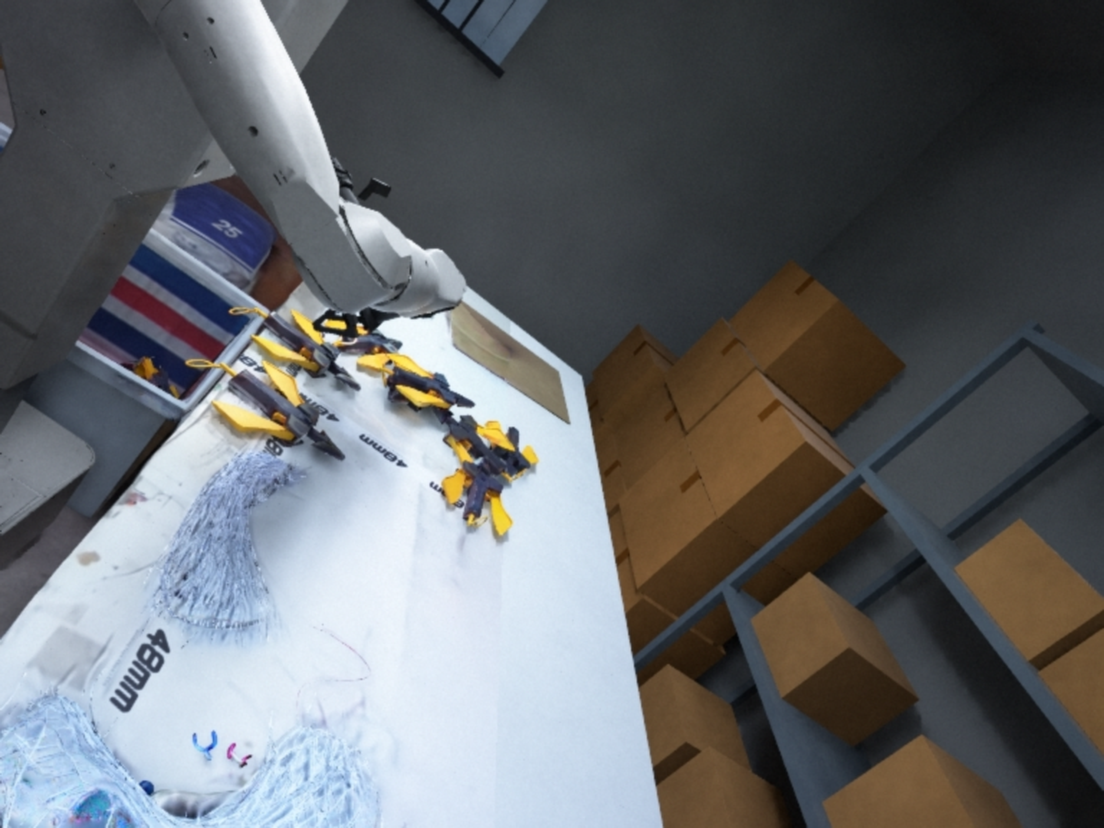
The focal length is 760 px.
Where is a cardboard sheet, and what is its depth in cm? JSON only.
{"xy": [525, 362], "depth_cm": 235.2}
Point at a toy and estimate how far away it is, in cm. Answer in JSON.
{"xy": [424, 385], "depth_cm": 158.9}
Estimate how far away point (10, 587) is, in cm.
152.4
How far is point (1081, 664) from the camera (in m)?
1.466
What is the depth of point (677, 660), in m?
2.730
